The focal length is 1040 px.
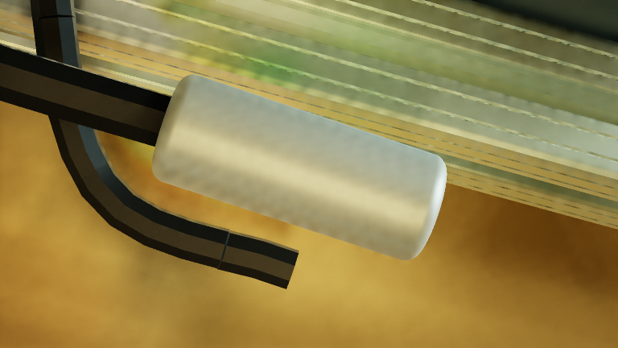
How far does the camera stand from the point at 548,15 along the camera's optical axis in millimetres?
268

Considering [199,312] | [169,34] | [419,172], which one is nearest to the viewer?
[419,172]

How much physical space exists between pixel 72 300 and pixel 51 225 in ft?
0.067

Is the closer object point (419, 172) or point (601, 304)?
point (419, 172)

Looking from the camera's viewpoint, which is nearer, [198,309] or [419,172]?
[419,172]

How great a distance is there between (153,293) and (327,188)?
94mm

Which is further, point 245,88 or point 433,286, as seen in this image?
point 433,286

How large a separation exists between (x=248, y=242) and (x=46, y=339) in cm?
6.1

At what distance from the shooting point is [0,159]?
27.7cm

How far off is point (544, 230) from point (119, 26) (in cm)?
13.0

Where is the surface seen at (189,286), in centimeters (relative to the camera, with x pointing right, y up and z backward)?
(-3.1, -3.0, -27.5)

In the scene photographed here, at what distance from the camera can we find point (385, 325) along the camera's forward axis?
0.279m

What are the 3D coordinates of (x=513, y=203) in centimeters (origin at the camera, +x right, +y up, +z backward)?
(5.8, -0.8, -29.4)

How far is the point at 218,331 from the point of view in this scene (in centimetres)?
27.3

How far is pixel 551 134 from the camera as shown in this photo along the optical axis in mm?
259

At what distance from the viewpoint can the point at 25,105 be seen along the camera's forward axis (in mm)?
199

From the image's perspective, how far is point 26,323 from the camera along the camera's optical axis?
26.6 cm

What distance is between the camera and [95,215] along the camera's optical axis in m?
0.276

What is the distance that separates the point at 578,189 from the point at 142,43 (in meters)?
0.117

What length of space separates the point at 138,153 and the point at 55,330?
52 millimetres

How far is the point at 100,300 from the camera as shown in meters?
0.270

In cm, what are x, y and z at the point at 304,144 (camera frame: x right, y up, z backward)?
(-0.1, 0.6, -19.6)

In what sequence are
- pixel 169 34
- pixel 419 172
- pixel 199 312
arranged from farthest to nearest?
pixel 199 312, pixel 169 34, pixel 419 172
